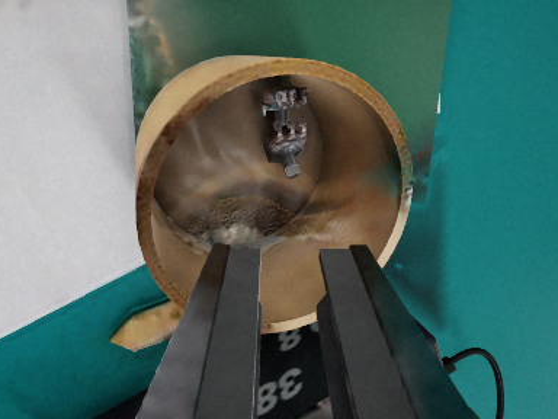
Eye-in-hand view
the potentiometer at 279,99 camera distance = 14.5 cm
the potentiometer at 279,99 to the point at 343,399 straight line = 10.4 cm
nearer to lens (the point at 50,76 / the point at 343,399) = the point at 343,399
farthest of the point at 51,172 and the point at 519,175 = the point at 519,175
the point at 48,256 depth (from camera) = 16.7 cm
the point at 393,0 depth estimate = 17.3 cm
the point at 288,271 z distance from camera = 16.4 cm
